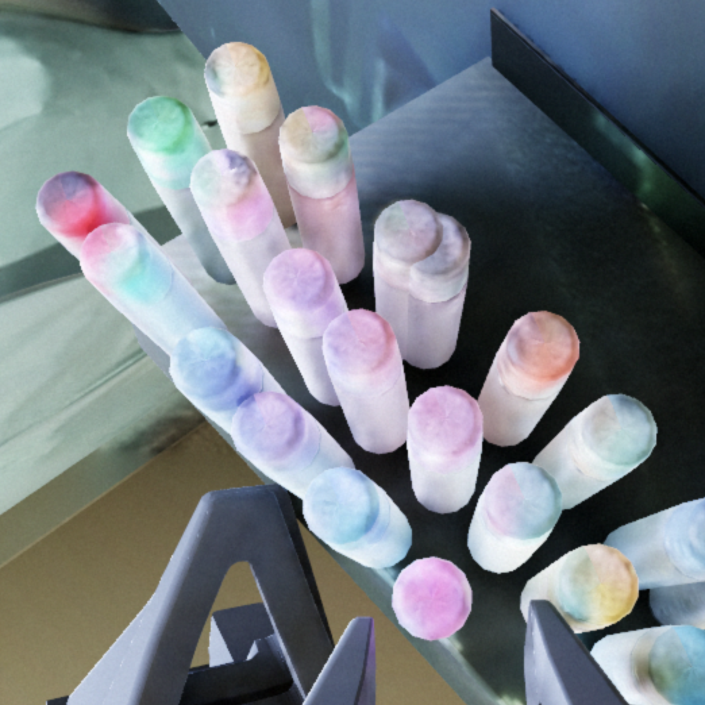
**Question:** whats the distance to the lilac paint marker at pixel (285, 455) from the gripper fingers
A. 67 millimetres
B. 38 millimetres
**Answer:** B

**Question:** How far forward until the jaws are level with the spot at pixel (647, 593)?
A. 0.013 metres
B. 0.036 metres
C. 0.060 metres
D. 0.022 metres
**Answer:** B

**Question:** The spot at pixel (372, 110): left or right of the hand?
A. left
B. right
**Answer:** A

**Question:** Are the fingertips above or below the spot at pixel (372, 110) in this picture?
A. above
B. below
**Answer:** B

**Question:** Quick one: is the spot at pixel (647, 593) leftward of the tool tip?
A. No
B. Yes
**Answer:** A

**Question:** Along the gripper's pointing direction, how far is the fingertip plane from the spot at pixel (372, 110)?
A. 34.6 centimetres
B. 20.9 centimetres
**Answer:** B

